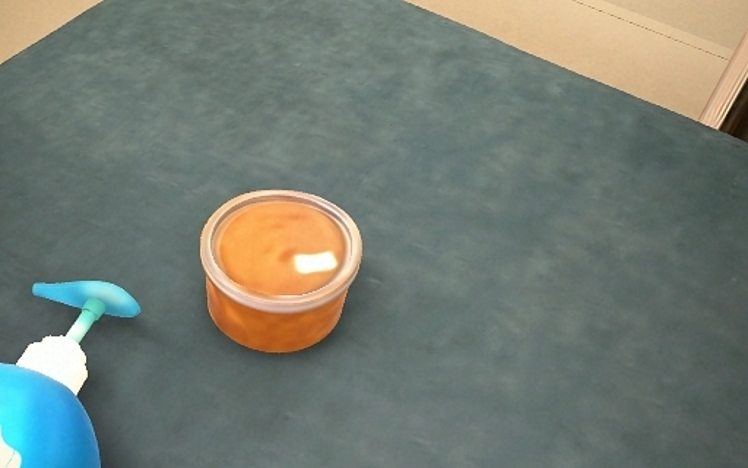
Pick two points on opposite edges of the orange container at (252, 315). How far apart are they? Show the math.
Real span ≈ 7.8 cm
Endpoints: (208, 311), (335, 323)
Span in pixels = √((335 − 208)² + (323 − 311)²) = 128 px
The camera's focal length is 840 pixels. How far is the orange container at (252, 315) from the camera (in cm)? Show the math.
Depth = focal length × real span / span in pixels = 840 × 7.8 / 128 = 51.2 cm
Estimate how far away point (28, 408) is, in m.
0.389
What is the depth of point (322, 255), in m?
0.491
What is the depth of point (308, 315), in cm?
47.9
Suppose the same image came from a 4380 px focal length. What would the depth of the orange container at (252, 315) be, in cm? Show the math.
Depth = focal length × real span / span in pixels = 4380 × 7.8 / 128 = 266.9 cm
